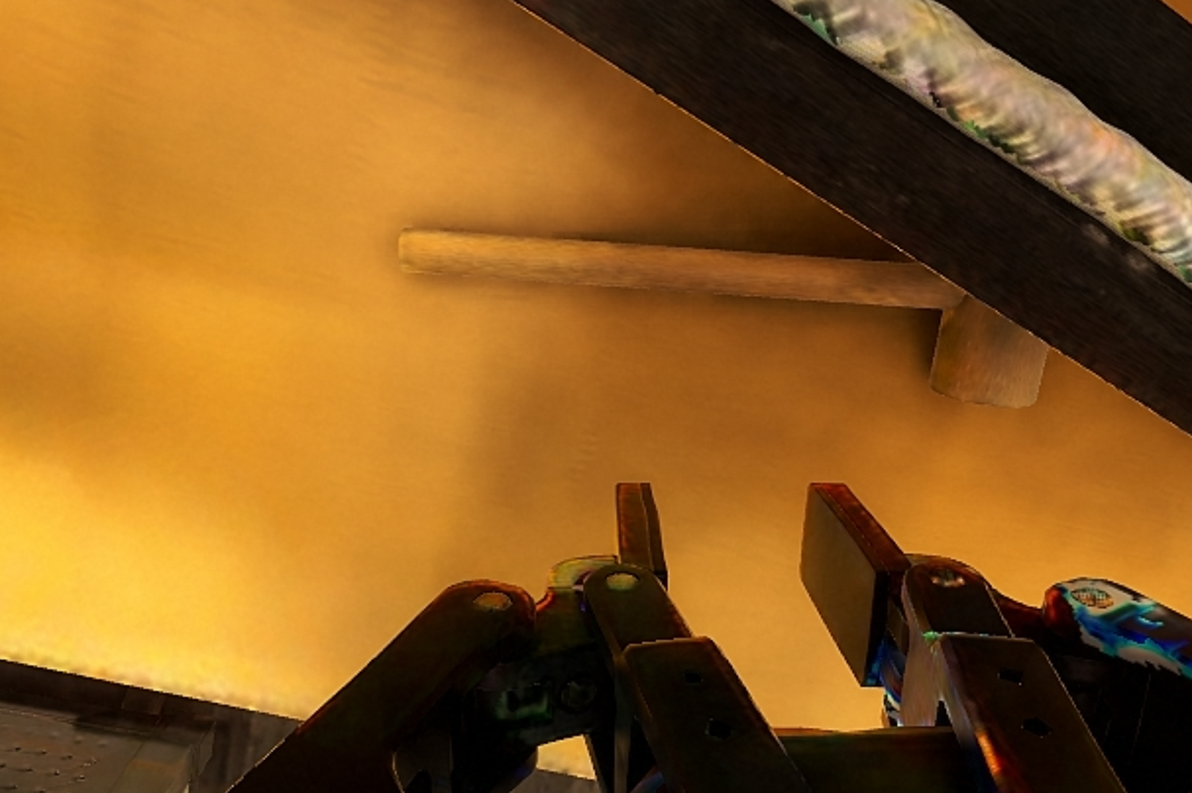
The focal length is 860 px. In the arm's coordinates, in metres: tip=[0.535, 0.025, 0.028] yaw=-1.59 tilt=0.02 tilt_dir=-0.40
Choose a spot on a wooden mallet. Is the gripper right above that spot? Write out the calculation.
Wooden mallet: pixel (967, 348)
Going straight down, the gripper lands at: (671, 402)
Error right in the picture ≈ 0.076 m
Error up in the picture ≈ 0.021 m
Picture right, in the arm's axes = (cos(yaw), sin(yaw)) = (cos(-1.59), sin(-1.59)) = (-0.019, -1.000)
Picture up, in the arm's axes = (-sin(yaw), cos(yaw)) = (1.000, -0.019)
Move = error right × picture right + error up × picture up = 0.076 × (-0.019, -1.000) + 0.021 × (1.000, -0.019) = (0.020, -0.076) m
New position = tip + move = (0.535, 0.025) + (0.020, -0.076) = (0.555, -0.051) m
Distance to move = √(0.020² + (-0.076)²) = 0.079 m
Lined up (within 0.02 m)? 0.079 ≥ 0.02, so no
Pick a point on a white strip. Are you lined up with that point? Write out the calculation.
White strip: pixel (1071, 161)
Going straight down, the gripper lands at: (671, 402)
Error right in the picture ≈ 0.070 m
Error up in the picture ≈ 0.069 m
Picture right, in the arm's axes = (cos(yaw), sin(yaw)) = (cos(-1.59), sin(-1.59)) = (-0.019, -1.000)
Picture up, in the arm's axes = (-sin(yaw), cos(yaw)) = (1.000, -0.019)
Move = error right × picture right + error up × picture up = 0.070 × (-0.019, -1.000) + 0.069 × (1.000, -0.019) = (0.068, -0.071) m
New position = tip + move = (0.535, 0.025) + (0.068, -0.071) = (0.603, -0.046) m
Distance to move = √(0.068² + (-0.071)²) = 0.098 m
Lined up (within 0.02 m)? 0.098 ≥ 0.02, so no
